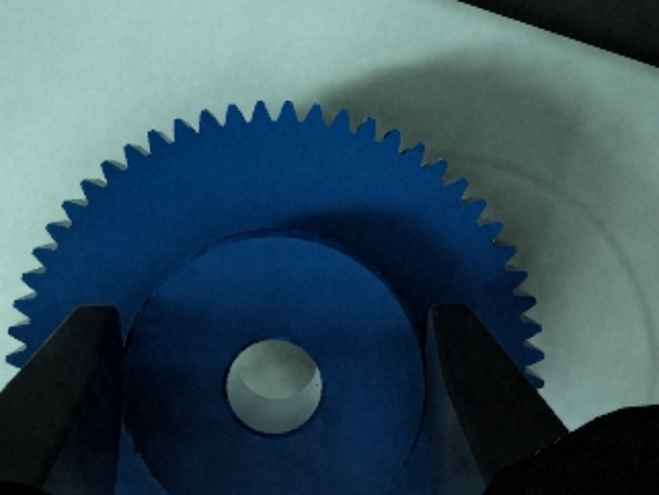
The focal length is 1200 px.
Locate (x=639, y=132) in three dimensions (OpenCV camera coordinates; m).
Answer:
(0.043, -0.016, 0.169)

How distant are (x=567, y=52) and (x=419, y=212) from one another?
0.044m

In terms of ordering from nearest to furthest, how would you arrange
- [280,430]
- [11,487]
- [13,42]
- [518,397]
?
[11,487] < [518,397] < [280,430] < [13,42]

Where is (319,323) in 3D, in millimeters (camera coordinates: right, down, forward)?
(-1, 8, 129)

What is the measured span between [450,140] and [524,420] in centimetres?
6.8

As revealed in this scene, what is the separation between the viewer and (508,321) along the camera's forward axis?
0.459ft

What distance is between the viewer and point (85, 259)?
0.138 meters

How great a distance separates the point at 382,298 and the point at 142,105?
56 mm

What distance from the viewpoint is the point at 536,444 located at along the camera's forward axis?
0.105 m

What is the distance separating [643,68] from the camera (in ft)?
0.553

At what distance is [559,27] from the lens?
0.174 m

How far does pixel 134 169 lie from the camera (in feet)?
0.451

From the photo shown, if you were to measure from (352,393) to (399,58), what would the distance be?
5.7 cm

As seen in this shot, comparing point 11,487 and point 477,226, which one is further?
point 477,226

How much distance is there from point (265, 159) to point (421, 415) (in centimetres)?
3.4

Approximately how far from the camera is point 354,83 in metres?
0.168

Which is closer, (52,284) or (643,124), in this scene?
(52,284)

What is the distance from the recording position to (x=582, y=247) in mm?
170

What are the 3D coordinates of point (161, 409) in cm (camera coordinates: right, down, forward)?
(-1.8, 1.7, 12.9)

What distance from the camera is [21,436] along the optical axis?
105mm

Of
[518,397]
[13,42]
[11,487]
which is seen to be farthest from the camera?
[13,42]

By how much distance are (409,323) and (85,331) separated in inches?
1.35

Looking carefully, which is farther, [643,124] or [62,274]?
[643,124]
